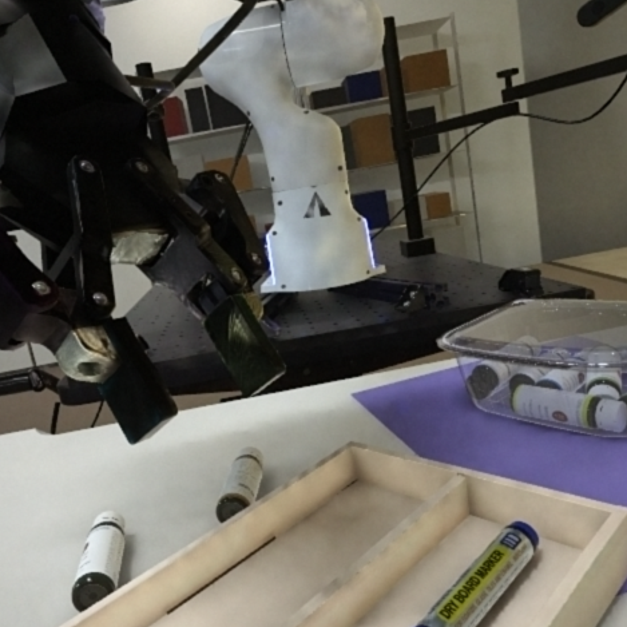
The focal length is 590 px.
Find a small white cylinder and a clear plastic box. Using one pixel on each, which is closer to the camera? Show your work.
Small white cylinder: pixel (107, 544), depth ≈ 36.4 cm
Clear plastic box: pixel (568, 370), depth ≈ 41.4 cm
Depths: 36.4 < 41.4
Answer: small white cylinder
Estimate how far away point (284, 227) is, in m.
0.835
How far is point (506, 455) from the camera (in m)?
0.422
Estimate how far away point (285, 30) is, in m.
0.765
